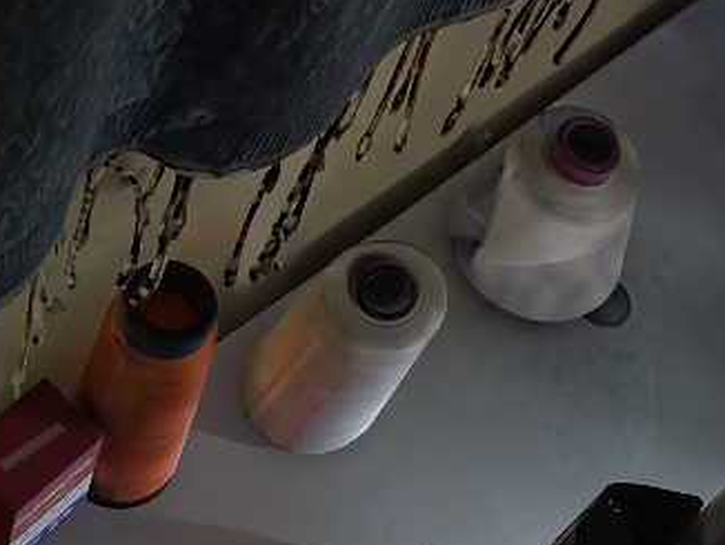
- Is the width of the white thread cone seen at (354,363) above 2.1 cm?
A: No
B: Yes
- B
